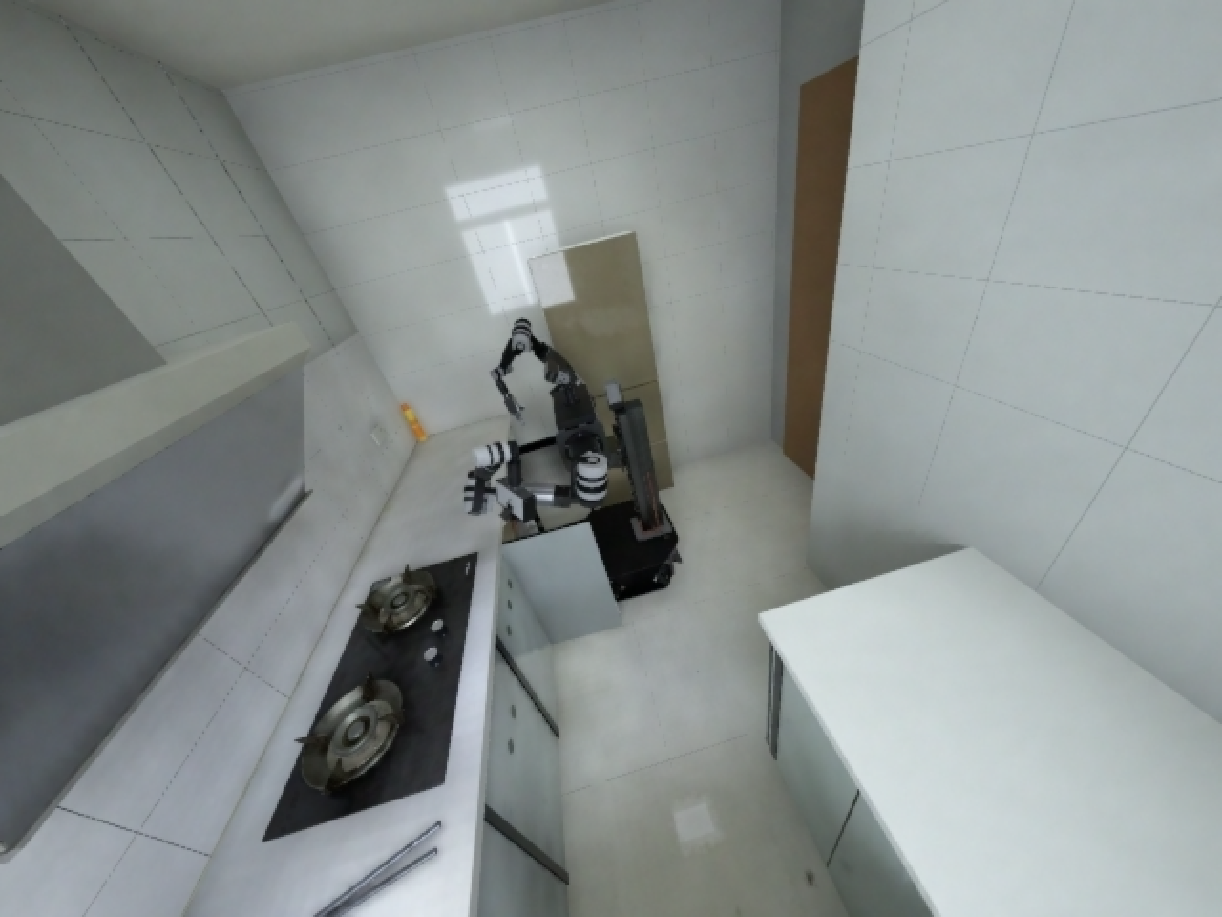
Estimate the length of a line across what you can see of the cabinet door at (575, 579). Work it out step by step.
Physical size: about 37.4 cm
Endpoints: (525, 595), (604, 570)
Apparent size = sqrt((604 - 525)^2 + (595 - 570)^2) = 83 px
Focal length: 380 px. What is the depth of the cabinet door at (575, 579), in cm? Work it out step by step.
Distance = focal length * physical size / apparent size = 380 * 37.4 / 83 = 171.2 cm
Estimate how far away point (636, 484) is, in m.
1.801
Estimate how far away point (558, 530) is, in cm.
152.3
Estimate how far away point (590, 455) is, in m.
1.281
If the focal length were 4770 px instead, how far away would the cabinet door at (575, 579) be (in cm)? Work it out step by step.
Distance = focal length * physical size / apparent size = 4770 * 37.4 / 83 = 2149.4 cm
